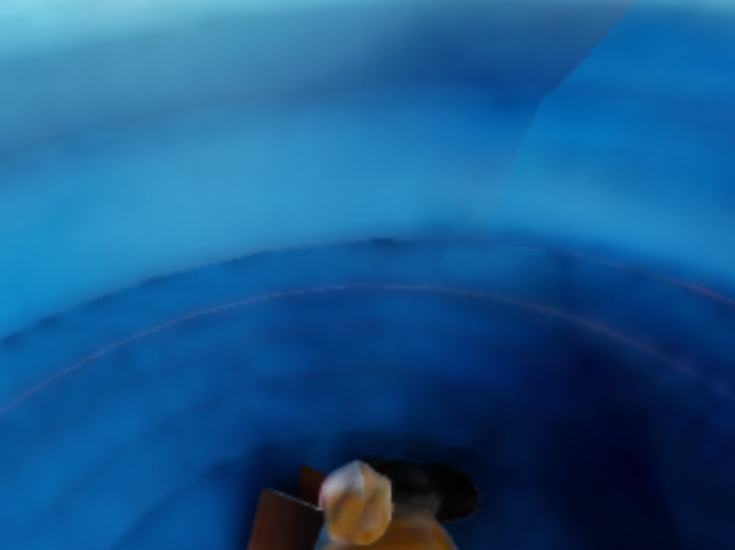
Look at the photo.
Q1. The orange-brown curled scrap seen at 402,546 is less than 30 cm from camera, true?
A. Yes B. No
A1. A.

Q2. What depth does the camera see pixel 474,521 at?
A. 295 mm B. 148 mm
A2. B.

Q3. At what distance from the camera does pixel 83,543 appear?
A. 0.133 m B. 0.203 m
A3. A.

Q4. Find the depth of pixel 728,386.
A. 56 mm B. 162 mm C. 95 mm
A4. C.

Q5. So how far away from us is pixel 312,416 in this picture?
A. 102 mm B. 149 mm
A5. B.

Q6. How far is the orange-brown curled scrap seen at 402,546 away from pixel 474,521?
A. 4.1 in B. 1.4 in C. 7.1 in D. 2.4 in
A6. B.

